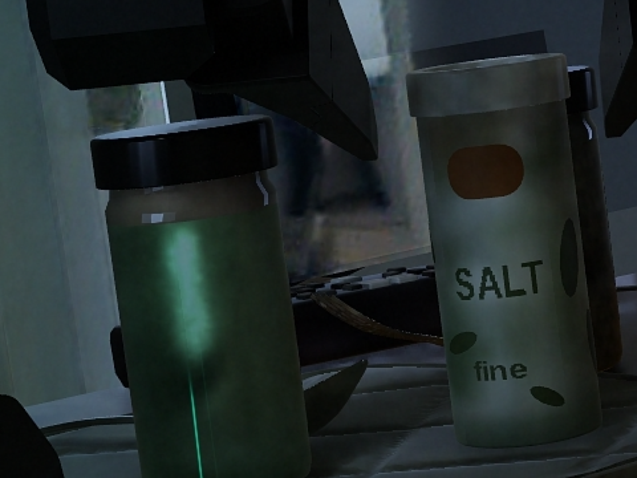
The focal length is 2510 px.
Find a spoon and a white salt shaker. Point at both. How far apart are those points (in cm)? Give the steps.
Spoon: at (327, 398), depth ≈ 64.3 cm
White salt shaker: at (496, 126), depth ≈ 61.4 cm
Offset across the image ≈ 8.1 cm
Depth offset = 64.3 - 61.4 = 2.9 cm
Distance = √(offset across the image² + depth offset²) = √(8.1² + 2.9²) = 8.6 cm
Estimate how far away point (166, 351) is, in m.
0.598
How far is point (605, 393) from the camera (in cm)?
68.2
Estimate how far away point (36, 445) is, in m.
0.300
